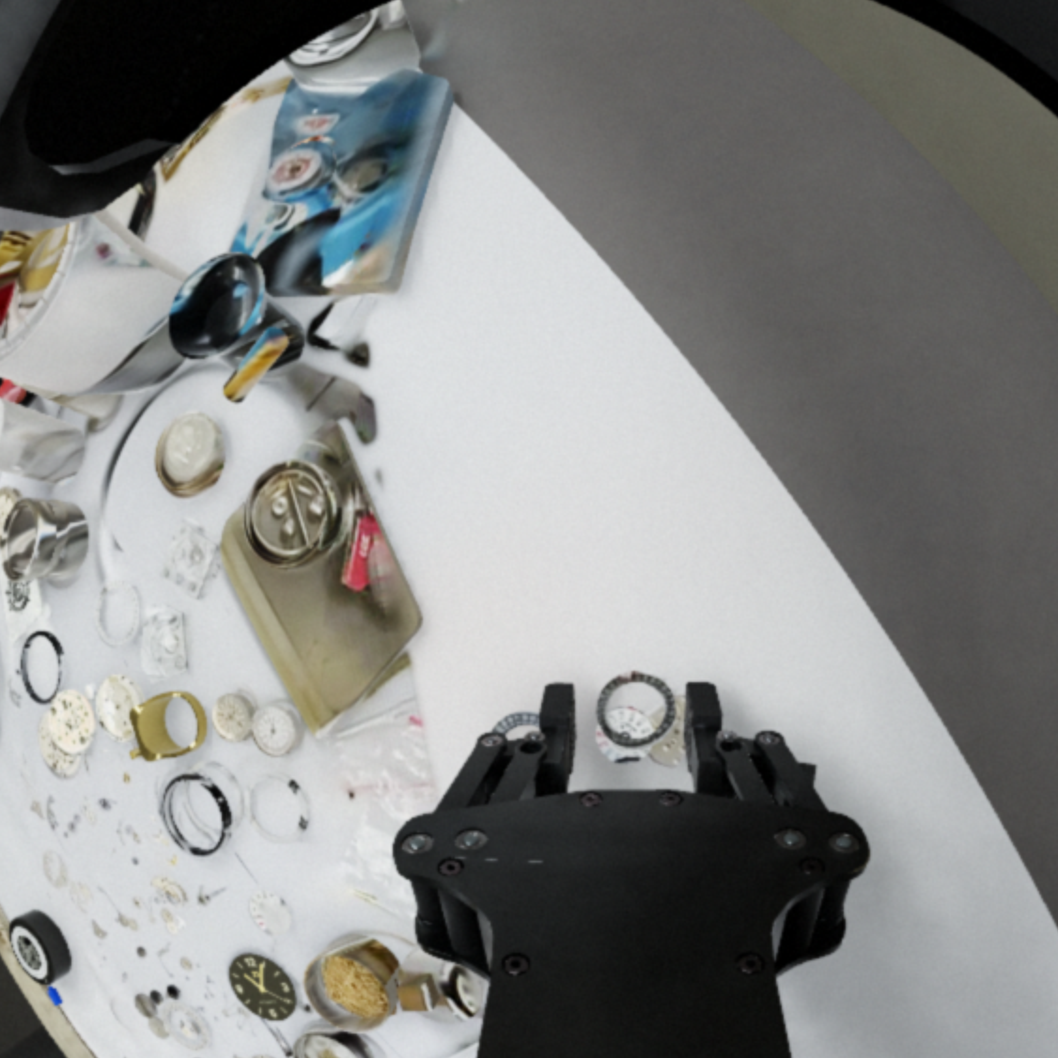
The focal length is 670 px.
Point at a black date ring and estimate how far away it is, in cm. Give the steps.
Position in the image: (653, 741)
Opposite edges: (618, 674), (653, 745)
Size in the image = sqrt((653 - 618)^2 + (745 - 674)^2) = 79 px
Physical size ≈ 2.4 cm
Distance from the camera = focal length * physical size / size in the image = 670 * 2.4 / 79 = 20.4 cm
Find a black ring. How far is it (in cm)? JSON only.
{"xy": [213, 790], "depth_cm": 19.5}
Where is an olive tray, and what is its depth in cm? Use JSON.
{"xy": [292, 547], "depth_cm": 19.2}
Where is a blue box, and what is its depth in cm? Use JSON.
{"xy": [365, 209], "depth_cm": 19.5}
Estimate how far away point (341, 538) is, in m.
0.196
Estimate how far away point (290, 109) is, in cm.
19.7
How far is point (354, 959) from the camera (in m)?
0.180
